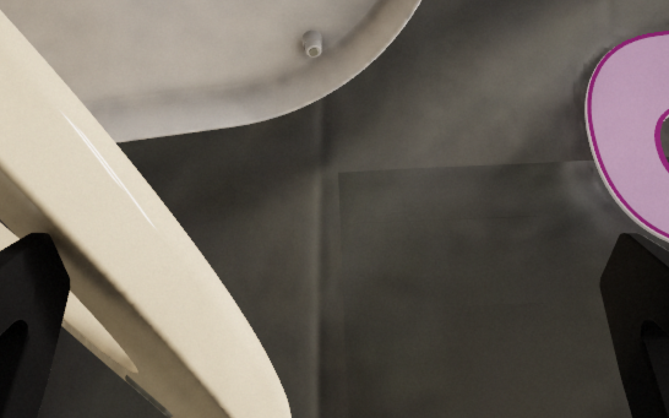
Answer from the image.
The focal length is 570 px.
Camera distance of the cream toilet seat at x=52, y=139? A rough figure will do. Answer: about 9 centimeters
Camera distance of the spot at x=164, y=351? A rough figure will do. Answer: about 11 centimeters
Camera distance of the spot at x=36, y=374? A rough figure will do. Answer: about 10 centimeters
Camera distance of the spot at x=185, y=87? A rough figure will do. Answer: about 44 centimeters
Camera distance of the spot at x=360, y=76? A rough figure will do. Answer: about 66 centimeters
